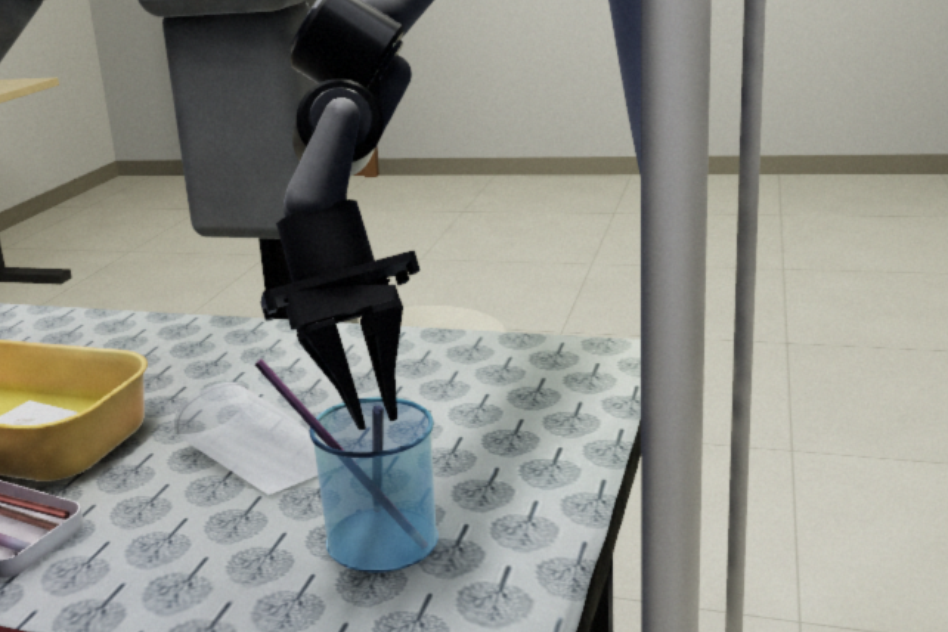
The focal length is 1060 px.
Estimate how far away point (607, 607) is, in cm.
114.4
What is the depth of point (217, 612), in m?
0.736
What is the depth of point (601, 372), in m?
1.042
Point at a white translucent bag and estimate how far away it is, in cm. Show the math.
Pixel: (211, 428)
Edge pixels: (190, 397), (312, 476)
Size in pixels = sqrt((312 - 190)^2 + (476 - 397)^2) = 145 px
Real size ≈ 12.7 cm
Depth = focal length * real size / size in pixels = 1060 * 12.7 / 145 = 92.8 cm
